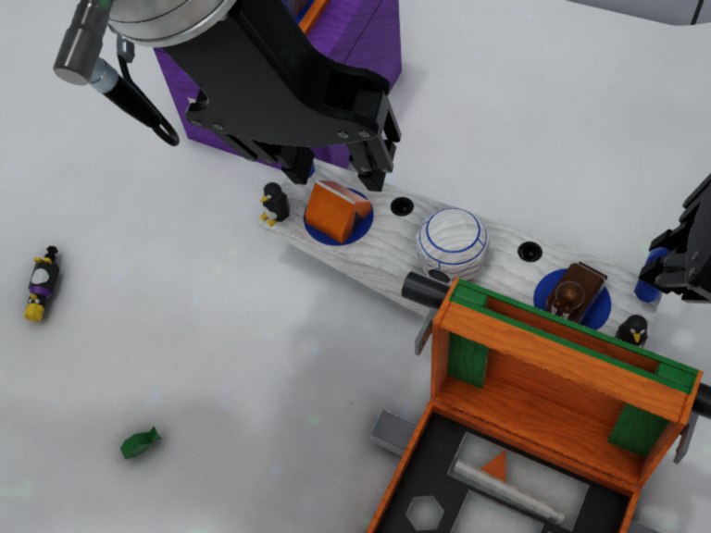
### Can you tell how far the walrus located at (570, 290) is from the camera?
That's 446 mm.

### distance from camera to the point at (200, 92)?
About 380 mm from the camera.

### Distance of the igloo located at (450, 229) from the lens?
467 mm.

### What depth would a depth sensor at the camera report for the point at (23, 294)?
The camera is 554 mm from the point at (23, 294).

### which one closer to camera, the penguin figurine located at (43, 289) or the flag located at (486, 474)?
I'd say the flag.

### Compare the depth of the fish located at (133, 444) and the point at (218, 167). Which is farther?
Farther: the point at (218, 167)

